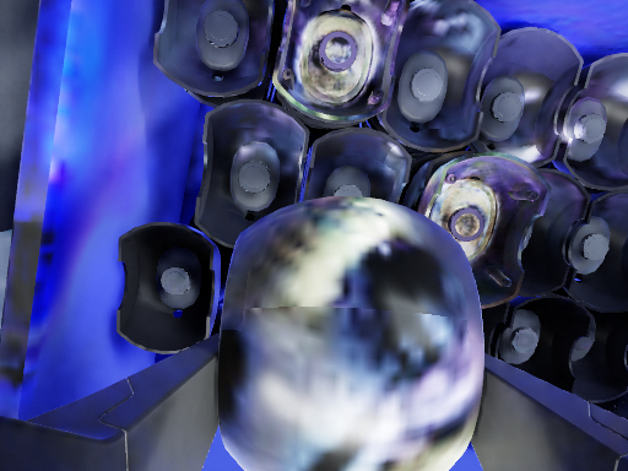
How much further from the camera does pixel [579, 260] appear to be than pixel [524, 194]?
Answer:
Approx. 0.081 metres
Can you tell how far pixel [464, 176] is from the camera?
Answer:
Approx. 0.240 metres
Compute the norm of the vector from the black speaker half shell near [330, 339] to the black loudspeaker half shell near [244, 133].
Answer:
Approx. 0.202 metres
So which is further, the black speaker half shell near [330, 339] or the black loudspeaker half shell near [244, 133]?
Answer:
The black loudspeaker half shell
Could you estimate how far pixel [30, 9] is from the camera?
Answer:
Approx. 0.220 metres
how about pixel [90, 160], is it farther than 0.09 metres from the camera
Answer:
Yes
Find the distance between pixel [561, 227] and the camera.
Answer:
Approx. 0.285 metres
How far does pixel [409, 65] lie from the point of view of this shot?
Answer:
Approx. 0.254 metres
